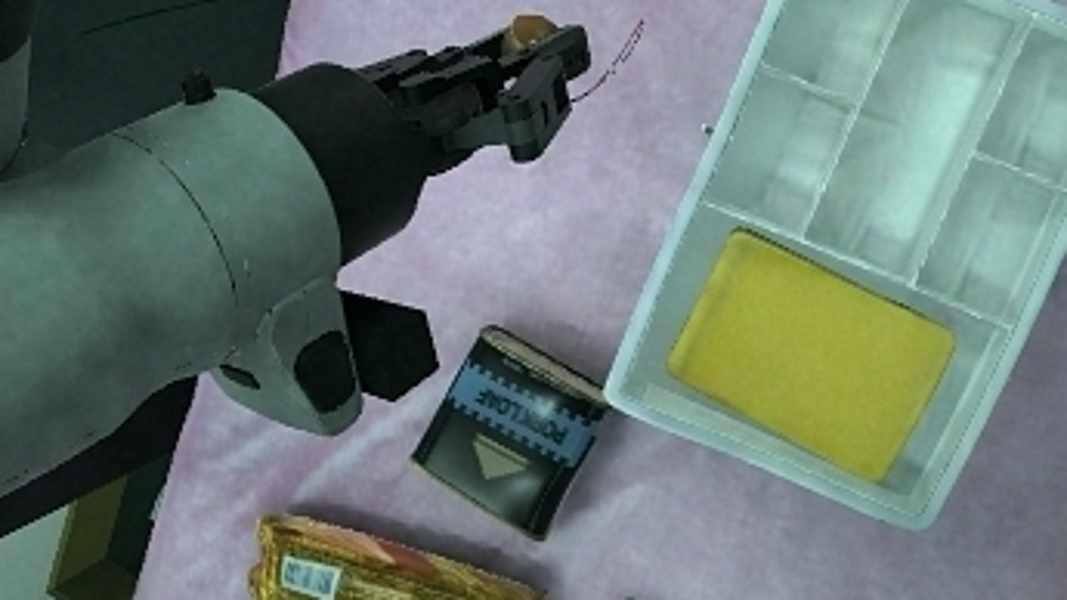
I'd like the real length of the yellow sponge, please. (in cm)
approximately 9.5cm

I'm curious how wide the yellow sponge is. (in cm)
approximately 6.7cm

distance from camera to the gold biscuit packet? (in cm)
approximately 69.6cm

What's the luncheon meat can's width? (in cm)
approximately 9.0cm

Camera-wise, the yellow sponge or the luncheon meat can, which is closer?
the yellow sponge

